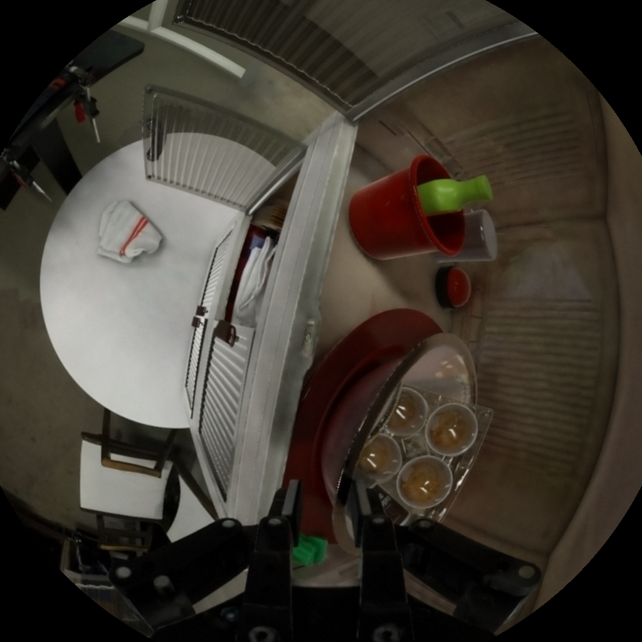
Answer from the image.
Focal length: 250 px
how far away is pixel <224, 526> from the camera in this shot
A) 2.6 inches
B) 4.0 inches
Answer: A
Depth check: which is nearer the camera, the red cup at <380, 212> or the bowl at <345, 439>?
A) the red cup
B) the bowl
Answer: B
Given 40 inches, is the red striped towel at <139, 234> nearer the camera than that?
A) Yes
B) No
Answer: A
Quick one: depth of the green bottle at <434, 201>?
A) 12.9 inches
B) 3.4 inches
C) 6.7 inches
Answer: C
From the camera, how far is pixel <160, 337>?
A) 22.5 inches
B) 12.0 inches
C) 41.9 inches
Answer: A
